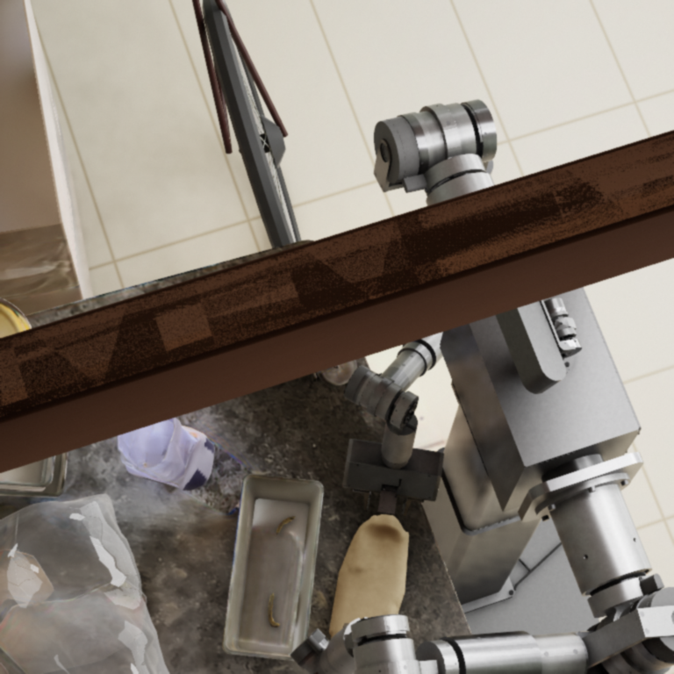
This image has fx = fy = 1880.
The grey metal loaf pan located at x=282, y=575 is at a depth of 3.08 meters.
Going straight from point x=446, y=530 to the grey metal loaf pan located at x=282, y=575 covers 0.36 meters.
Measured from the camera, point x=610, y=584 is 2.53 meters away.
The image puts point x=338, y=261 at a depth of 1.33 meters.
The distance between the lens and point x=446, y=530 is 3.30 meters.
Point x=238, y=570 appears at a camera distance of 3.03 meters.
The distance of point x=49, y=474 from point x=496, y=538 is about 0.78 meters.
